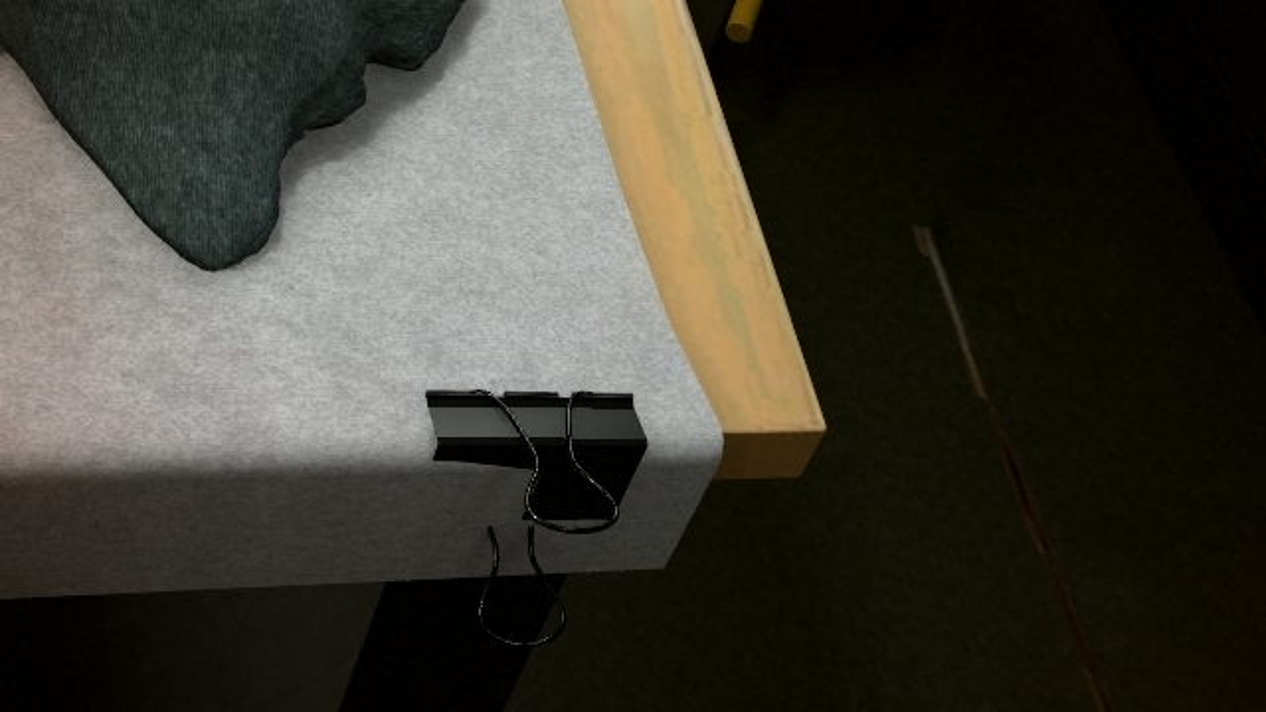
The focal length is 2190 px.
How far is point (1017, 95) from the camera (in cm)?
213.4
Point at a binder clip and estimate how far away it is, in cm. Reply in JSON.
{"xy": [527, 430], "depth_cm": 69.2}
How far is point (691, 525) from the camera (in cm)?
166.6
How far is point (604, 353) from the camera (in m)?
0.728
